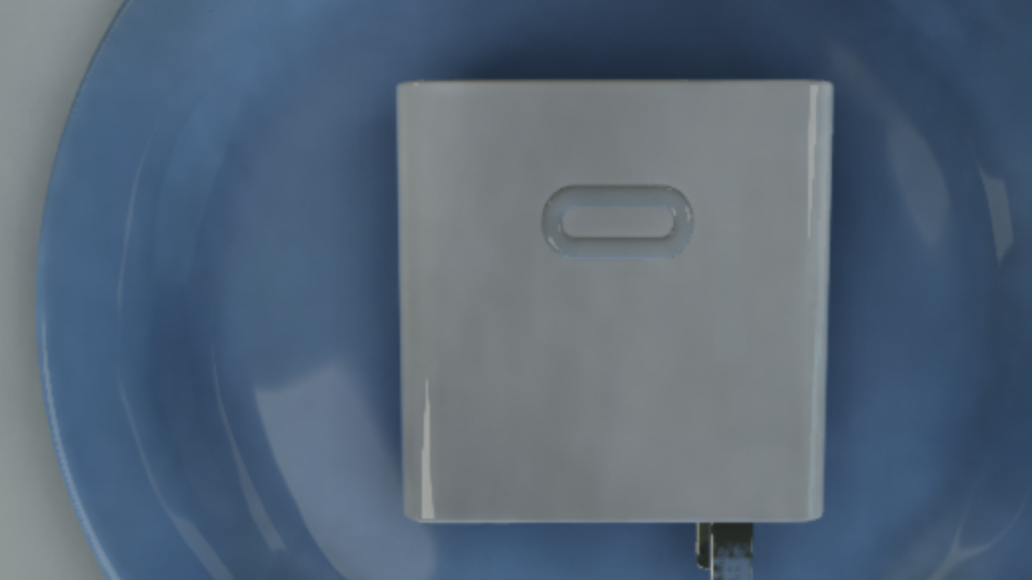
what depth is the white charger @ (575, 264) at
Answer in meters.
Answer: That's 0.112 meters.
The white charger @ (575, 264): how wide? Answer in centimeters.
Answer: I'd estimate 5.7 centimeters.
